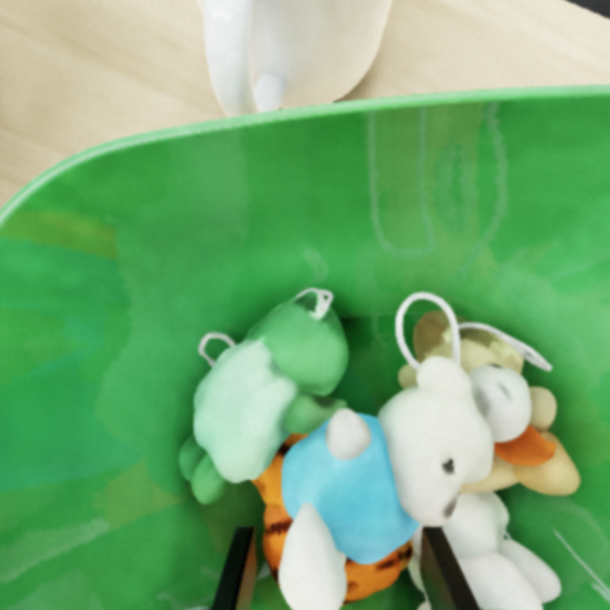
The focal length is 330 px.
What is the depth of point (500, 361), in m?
0.123
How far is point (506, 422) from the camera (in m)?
0.107
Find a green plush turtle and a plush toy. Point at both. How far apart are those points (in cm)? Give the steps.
Green plush turtle: at (282, 389), depth ≈ 10.6 cm
Plush toy: at (410, 446), depth ≈ 9.1 cm
Difference in the image plane ≈ 3.9 cm
Depth difference = 10.6 - 9.1 = 1.5 cm
Straight-line distance = √(difference in the image plane² + depth difference²) = √(3.9² + 1.5²) = 4.2 cm
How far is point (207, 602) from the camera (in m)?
0.120
